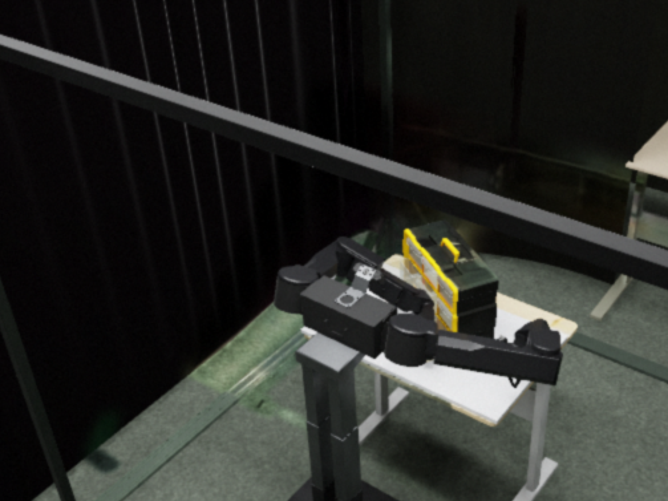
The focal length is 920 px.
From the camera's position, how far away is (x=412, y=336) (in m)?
2.438

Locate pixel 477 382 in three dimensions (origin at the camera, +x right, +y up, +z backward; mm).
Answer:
(474, -435, -3031)

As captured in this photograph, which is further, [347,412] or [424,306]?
[424,306]

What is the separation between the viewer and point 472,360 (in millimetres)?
2455

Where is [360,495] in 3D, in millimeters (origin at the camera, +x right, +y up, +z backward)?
(84, -774, -2894)

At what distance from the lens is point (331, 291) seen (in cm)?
260.9

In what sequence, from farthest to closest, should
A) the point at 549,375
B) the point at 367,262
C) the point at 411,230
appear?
the point at 411,230 → the point at 367,262 → the point at 549,375

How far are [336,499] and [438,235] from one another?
37.62 inches

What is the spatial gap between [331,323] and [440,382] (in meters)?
0.626

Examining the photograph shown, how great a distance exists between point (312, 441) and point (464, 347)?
2.039 feet

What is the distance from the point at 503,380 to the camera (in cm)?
302.9

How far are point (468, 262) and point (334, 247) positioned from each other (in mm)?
451

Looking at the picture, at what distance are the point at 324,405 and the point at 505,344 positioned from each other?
0.588 m

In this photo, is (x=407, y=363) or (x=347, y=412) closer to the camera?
(x=407, y=363)

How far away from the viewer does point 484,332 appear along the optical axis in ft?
10.137

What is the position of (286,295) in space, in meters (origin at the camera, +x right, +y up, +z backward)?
(-0.139, -0.131, -2.663)

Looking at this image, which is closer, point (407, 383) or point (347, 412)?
point (347, 412)

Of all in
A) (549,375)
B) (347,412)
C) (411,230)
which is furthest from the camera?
(411,230)

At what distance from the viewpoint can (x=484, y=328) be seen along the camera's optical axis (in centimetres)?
306.6

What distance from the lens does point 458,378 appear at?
305.1cm

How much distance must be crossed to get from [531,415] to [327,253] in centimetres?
107.7

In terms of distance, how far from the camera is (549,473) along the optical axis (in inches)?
142.86

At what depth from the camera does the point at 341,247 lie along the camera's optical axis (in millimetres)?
2984
